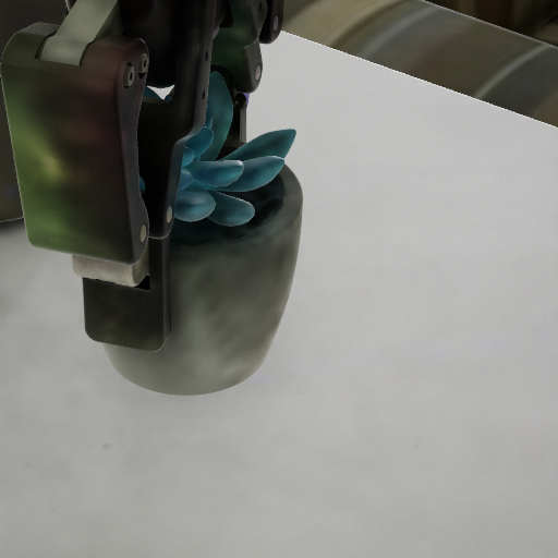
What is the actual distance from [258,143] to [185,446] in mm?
94

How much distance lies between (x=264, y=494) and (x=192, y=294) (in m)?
0.069

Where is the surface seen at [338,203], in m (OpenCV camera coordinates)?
(0.020, -0.026, 0.646)

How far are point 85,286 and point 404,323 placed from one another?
0.137 meters

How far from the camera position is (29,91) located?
0.417 meters

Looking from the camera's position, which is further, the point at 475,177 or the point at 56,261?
the point at 475,177

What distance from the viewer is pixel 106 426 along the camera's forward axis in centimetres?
54.9

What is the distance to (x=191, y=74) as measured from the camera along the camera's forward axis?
1.491ft

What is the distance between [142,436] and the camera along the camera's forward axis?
21.49 inches

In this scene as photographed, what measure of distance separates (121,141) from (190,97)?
3.9cm

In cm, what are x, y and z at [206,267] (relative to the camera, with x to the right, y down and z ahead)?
(-1.8, -0.3, 48.7)

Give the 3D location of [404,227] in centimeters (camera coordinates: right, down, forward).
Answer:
(4.2, -1.7, 63.6)

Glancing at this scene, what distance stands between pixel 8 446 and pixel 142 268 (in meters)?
0.095

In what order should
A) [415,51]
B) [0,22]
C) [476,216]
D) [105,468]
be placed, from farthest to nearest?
[415,51] → [476,216] → [0,22] → [105,468]

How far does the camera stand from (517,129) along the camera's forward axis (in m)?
0.688

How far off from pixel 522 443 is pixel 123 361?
0.119 metres

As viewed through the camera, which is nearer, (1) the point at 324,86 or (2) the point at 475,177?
(2) the point at 475,177

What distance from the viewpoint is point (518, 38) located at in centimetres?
84.7

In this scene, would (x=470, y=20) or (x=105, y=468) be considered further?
(x=470, y=20)

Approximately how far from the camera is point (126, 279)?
468mm

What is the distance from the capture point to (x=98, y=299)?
0.489 metres

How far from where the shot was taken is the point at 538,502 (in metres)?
0.528

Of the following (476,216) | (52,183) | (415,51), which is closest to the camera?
(52,183)
